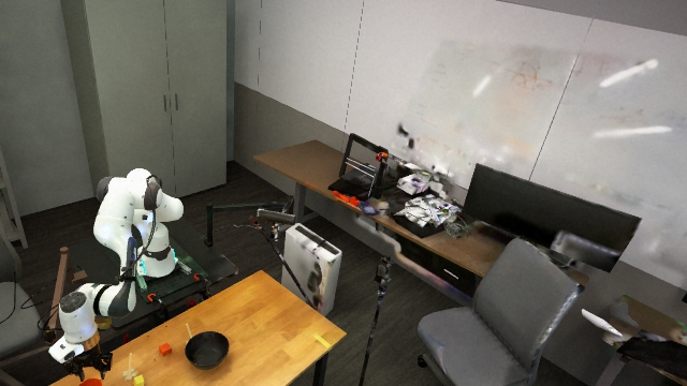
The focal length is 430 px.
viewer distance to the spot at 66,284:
10 feet
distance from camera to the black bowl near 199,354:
6 feet
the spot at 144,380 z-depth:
5 feet
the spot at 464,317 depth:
8 feet
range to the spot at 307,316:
7 feet
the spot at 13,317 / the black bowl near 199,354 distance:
3 feet
